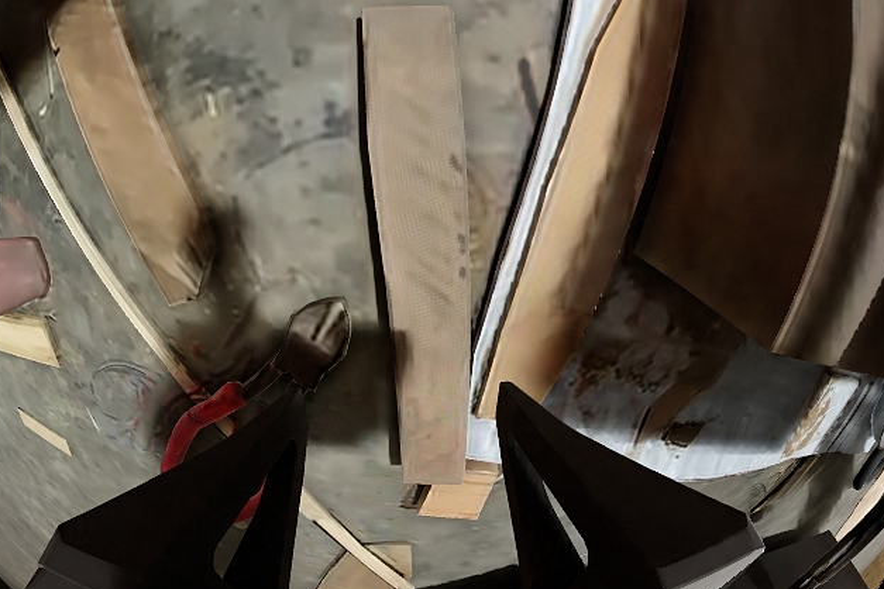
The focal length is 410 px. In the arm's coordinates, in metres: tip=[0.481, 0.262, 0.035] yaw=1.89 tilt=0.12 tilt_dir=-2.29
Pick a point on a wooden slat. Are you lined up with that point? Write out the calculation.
Wooden slat: at (402, 102)
Spot straight below the gripper: (410, 304)
Offset right in the picture: about 0.000 m
Offset up in the picture: about 0.083 m
Picture right, in the arm's axes = (cos(yaw), sin(yaw)) = (cos(1.89), sin(1.89)) = (-0.314, 0.949)
Picture up, in the arm's axes = (-sin(yaw), cos(yaw)) = (-0.949, -0.314)
Move = offset right * picture right + offset up * picture up = 0.000 * (-0.314, 0.949) + 0.083 * (-0.949, -0.314) = (-0.079, -0.026) m
Goal = tip + move = (0.481, 0.262) + (-0.079, -0.026) = (0.402, 0.236) m
Length of the move = sqrt((-0.079)^2 + (-0.026)^2) = 0.083 m
Lined up (within 0.02 m)? 0.083 >= 0.02, so no
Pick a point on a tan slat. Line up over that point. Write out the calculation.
Tan slat: at (616, 161)
Spot straight below the gripper: (410, 304)
Offset right in the picture: about 0.088 m
Offset up in the picture: about 0.060 m
Picture right, in the arm's axes = (cos(yaw), sin(yaw)) = (cos(1.89), sin(1.89)) = (-0.314, 0.949)
Picture up, in the arm's axes = (-sin(yaw), cos(yaw)) = (-0.949, -0.314)
Move = offset right * picture right + offset up * picture up = 0.088 * (-0.314, 0.949) + 0.060 * (-0.949, -0.314) = (-0.085, 0.065) m
Goal = tip + move = (0.481, 0.262) + (-0.085, 0.065) = (0.396, 0.327) m
Length of the move = sqrt((-0.085)^2 + 0.065^2) = 0.107 m
Lined up before moving (within 0.02 m)? 0.107 >= 0.02, so no
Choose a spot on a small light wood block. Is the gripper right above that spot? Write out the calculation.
Small light wood block: at (436, 505)
Spot straight below the gripper: (410, 304)
Offset right in the picture: about 0.012 m
Offset up in the picture: about -0.138 m
Picture right, in the arm's axes = (cos(yaw), sin(yaw)) = (cos(1.89), sin(1.89)) = (-0.314, 0.949)
Picture up, in the arm's axes = (-sin(yaw), cos(yaw)) = (-0.949, -0.314)
Move = offset right * picture right + offset up * picture up = 0.012 * (-0.314, 0.949) + (-0.138) * (-0.949, -0.314) = (0.127, 0.055) m
Goal = tip + move = (0.481, 0.262) + (0.127, 0.055) = (0.608, 0.317) m
Length of the move = sqrt(0.127^2 + 0.055^2) = 0.138 m
Lined up (within 0.02 m)? 0.138 >= 0.02, so no
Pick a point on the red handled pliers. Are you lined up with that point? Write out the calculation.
Red handled pliers: at (317, 331)
Spot straight below the gripper: (410, 304)
Offset right in the picture: about -0.043 m
Offset up in the picture: about -0.016 m
Picture right, in the arm's axes = (cos(yaw), sin(yaw)) = (cos(1.89), sin(1.89)) = (-0.314, 0.949)
Picture up, in the arm's axes = (-sin(yaw), cos(yaw)) = (-0.949, -0.314)
Move = offset right * picture right + offset up * picture up = -0.043 * (-0.314, 0.949) + (-0.016) * (-0.949, -0.314) = (0.029, -0.036) m
Goal = tip + move = (0.481, 0.262) + (0.029, -0.036) = (0.510, 0.226) m
Length of the move = sqrt(0.029^2 + (-0.036)^2) = 0.046 m
Lined up (within 0.02 m)? 0.046 >= 0.02, so no
